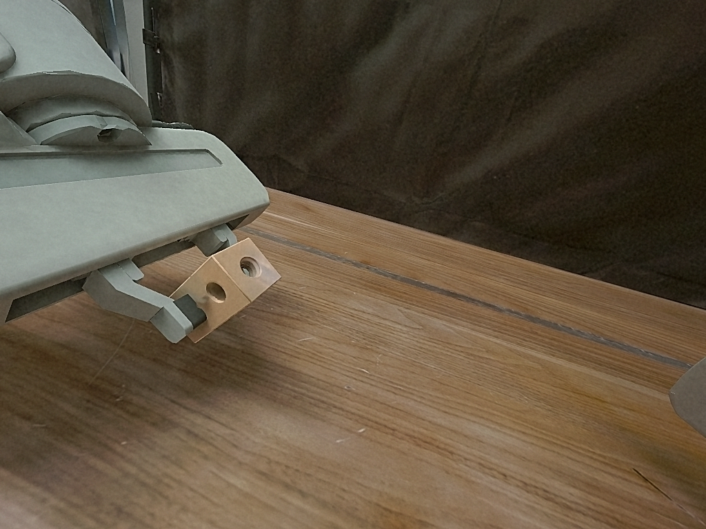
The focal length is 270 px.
The wooden block at pixel (227, 282) and pixel (318, 124) differ in depth, and the closer of them is the wooden block at pixel (227, 282).
The photo places pixel (573, 96) at a depth of 48.3 cm.
For pixel (527, 302) versus pixel (629, 171), the deeper object is pixel (629, 171).
